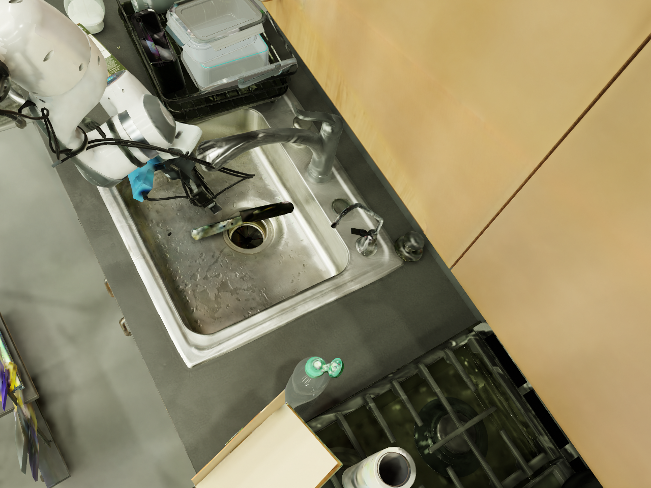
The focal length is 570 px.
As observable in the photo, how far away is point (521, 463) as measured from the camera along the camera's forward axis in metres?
0.94

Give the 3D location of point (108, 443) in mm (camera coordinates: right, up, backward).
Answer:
(-663, -609, -1739)

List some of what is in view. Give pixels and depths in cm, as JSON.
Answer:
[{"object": "knife", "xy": [255, 212], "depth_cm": 132.5}, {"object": "tap spout", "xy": [227, 151], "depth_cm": 103.0}, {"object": "stove grate", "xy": [515, 479], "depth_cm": 94.6}, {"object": "sink stopper", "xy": [404, 246], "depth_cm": 121.6}, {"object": "dish rack", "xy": [285, 75], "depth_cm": 122.6}]

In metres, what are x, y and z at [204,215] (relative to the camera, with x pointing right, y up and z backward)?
(-0.281, 0.067, -1.321)

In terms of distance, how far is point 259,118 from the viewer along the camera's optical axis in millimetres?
1337

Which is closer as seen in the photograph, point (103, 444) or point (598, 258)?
point (598, 258)

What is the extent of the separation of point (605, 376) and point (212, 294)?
2.919 ft

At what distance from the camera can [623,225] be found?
0.41 metres

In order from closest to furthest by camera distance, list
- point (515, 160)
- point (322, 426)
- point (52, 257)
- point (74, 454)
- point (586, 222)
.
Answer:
point (586, 222)
point (515, 160)
point (322, 426)
point (74, 454)
point (52, 257)

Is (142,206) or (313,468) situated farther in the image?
(142,206)

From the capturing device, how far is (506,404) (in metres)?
1.02

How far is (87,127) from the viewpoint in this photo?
4.018ft

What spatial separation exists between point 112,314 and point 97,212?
34.53 inches

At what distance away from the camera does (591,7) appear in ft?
1.19

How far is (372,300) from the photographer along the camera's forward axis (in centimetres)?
115.3

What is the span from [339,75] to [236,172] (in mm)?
453

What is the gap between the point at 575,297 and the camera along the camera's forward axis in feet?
1.56

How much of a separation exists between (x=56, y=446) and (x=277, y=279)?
94.2 cm
